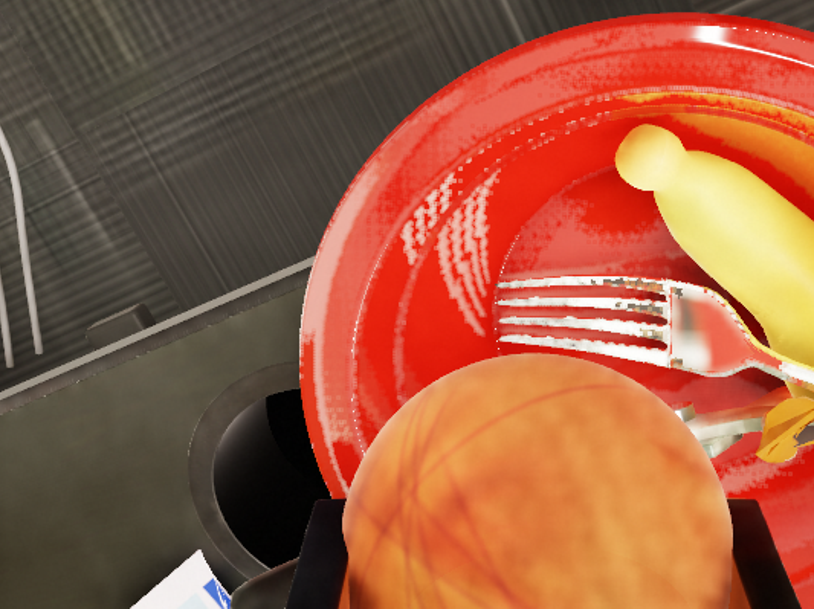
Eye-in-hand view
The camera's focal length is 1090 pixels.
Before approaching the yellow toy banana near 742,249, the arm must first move 0.05 meters to the right and 0.02 meters up.
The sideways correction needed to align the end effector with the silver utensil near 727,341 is 0.05 meters to the right.
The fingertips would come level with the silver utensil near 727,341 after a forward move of 0.09 meters.
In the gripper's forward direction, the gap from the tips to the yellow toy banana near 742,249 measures 0.09 meters.
